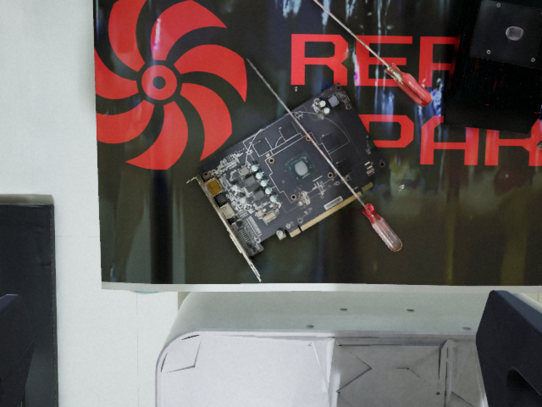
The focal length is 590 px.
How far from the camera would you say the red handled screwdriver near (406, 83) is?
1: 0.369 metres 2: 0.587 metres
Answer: 2: 0.587 metres
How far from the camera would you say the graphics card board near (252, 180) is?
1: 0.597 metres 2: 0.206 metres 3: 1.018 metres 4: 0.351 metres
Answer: 1: 0.597 metres
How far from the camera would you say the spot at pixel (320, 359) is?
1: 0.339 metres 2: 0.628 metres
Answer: 2: 0.628 metres
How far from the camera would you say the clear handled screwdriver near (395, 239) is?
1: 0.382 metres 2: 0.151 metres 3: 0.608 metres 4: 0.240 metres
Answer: 3: 0.608 metres
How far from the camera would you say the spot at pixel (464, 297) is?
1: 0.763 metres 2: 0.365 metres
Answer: 1: 0.763 metres
